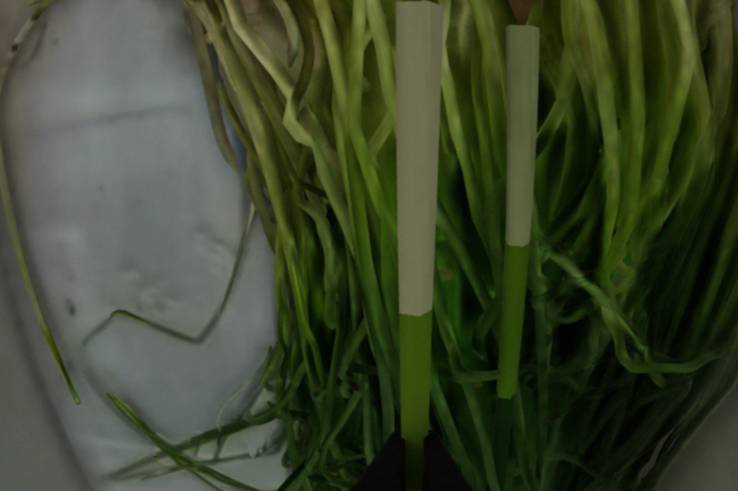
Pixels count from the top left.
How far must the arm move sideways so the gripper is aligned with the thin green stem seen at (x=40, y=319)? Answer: Just about 0.211m to the left.
